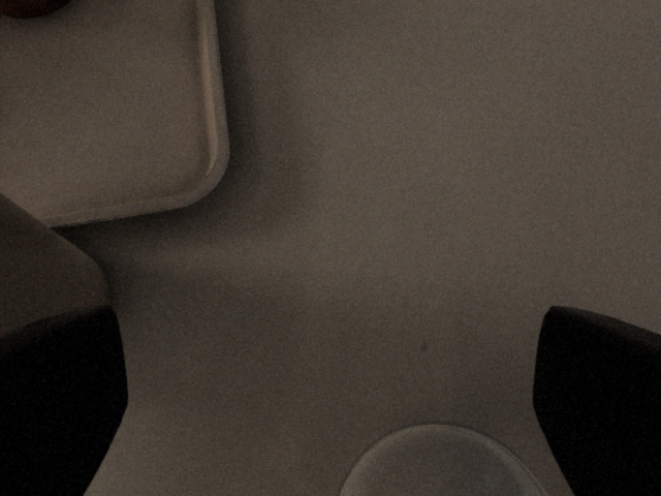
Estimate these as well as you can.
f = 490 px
Input: Could you check which is nearer to the camera, the surface at [620, 239] or the surface at [135, 50]?
Output: the surface at [620, 239]
Input: Estimate the distance that separates the surface at [517, 377] and the surface at [135, 50].
Output: 26.0 cm
Input: the depth at the surface at [656, 241]?
Output: 23.0 cm
Input: Give the 3D distance separating the surface at [594, 101] and the surface at [620, 239].
Output: 7.4 cm
Input: Estimate depth: the surface at [159, 349].
Output: 22.8 cm
